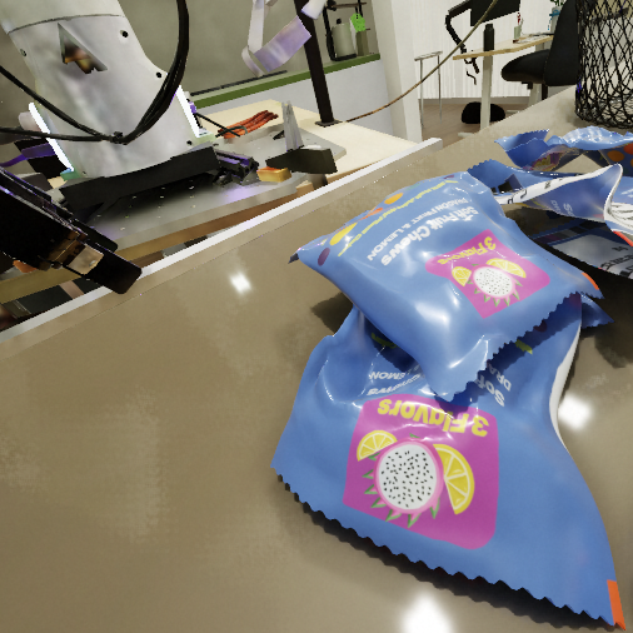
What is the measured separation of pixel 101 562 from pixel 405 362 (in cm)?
8.0

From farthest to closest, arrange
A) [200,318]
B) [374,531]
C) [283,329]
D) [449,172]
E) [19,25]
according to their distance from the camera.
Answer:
[19,25] > [449,172] > [200,318] > [283,329] > [374,531]

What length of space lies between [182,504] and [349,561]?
43 millimetres

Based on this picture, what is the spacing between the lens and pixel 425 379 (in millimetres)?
68

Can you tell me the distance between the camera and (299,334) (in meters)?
0.124

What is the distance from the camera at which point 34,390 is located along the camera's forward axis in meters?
0.144

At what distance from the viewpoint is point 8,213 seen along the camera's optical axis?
19.2 cm

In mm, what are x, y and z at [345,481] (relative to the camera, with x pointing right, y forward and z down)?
(7, 69, 31)

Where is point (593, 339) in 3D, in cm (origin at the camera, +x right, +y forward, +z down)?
(8.0, 8.5, 0.6)

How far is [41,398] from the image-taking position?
0.457ft

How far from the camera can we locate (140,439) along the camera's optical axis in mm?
111

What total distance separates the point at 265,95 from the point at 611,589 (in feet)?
7.376

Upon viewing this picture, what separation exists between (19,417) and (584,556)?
163 millimetres

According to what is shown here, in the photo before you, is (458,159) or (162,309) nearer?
(162,309)

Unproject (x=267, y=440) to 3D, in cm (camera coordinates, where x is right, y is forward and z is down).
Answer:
(-1.1, 9.7, 3.1)

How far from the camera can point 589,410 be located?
7.3 cm

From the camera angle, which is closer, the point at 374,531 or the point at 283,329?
the point at 374,531

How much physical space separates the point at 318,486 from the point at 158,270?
265mm

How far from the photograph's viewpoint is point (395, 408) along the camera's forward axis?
0.067 m

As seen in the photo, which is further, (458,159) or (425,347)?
(458,159)

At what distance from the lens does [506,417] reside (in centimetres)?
6.3

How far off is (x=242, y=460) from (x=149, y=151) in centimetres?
42.4

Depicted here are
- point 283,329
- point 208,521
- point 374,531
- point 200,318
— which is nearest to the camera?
point 374,531
